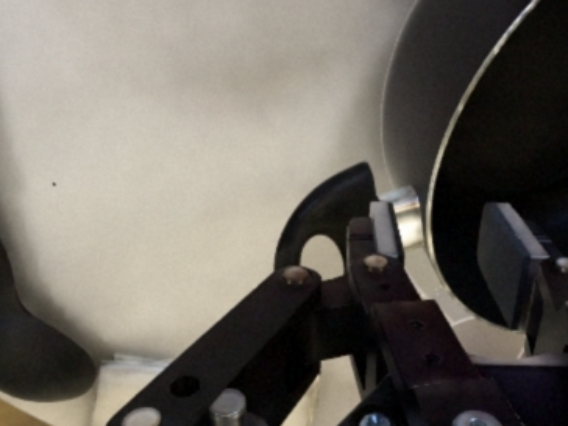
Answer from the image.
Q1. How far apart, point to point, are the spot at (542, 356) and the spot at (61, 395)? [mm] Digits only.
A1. 355

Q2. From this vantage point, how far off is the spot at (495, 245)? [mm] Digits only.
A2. 150

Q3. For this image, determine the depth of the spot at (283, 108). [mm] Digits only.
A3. 314

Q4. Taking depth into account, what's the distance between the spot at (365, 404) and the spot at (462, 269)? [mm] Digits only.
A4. 260

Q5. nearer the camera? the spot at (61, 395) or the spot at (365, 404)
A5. spot at (365, 404)

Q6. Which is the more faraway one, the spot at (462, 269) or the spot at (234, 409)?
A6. spot at (462, 269)

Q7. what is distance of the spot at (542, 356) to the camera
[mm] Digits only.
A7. 96

